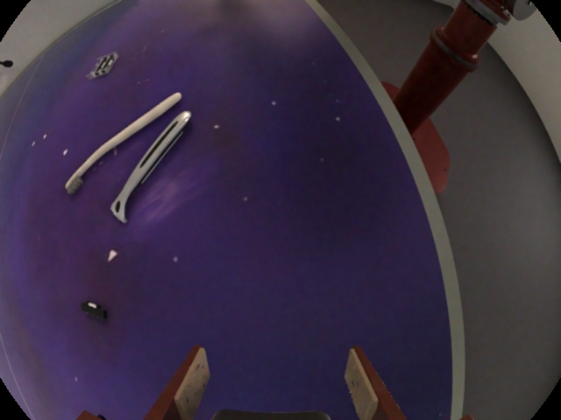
| depth of the point at (428, 192) | 19.3 cm |
| depth at the black bar at (91, 311) | 16.0 cm |
| the point at (489, 248) vs the silver razor handle at (131, 185) nearer | the silver razor handle at (131, 185) |
| distance camera to the white toothbrush at (124, 134) | 19.9 cm |
| 3D distance between the white toothbrush at (124, 134) and the point at (456, 329) | 41.6 cm |
